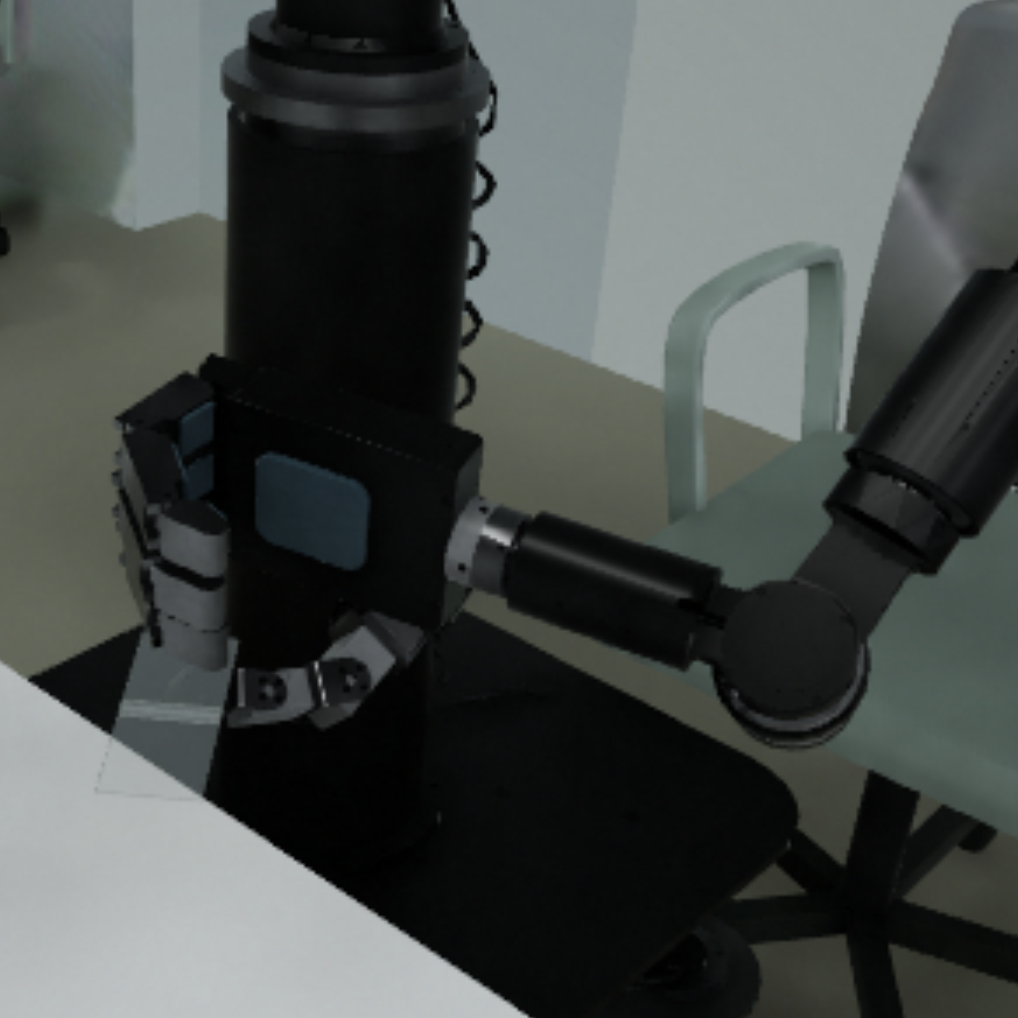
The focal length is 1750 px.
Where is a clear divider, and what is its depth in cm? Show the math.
Location: (145, 743)
Endpoints: (119, 704), (218, 727)
Span in the image = sqrt((218 - 119)^2 + (727 - 704)^2) = 102 px
True span: about 4.9 cm
Distance = focal length * true span / span in the image = 1750 * 4.9 / 102 = 84.1 cm
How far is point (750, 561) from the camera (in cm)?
155.4
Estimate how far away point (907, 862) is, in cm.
179.8
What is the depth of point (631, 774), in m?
1.40
